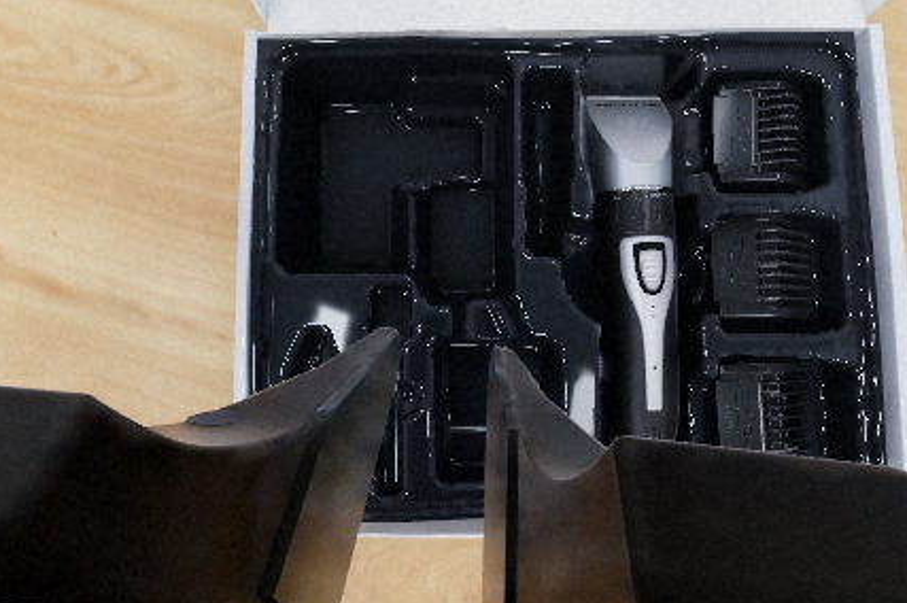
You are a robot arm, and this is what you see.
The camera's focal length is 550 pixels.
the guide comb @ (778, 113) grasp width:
0.04 metres
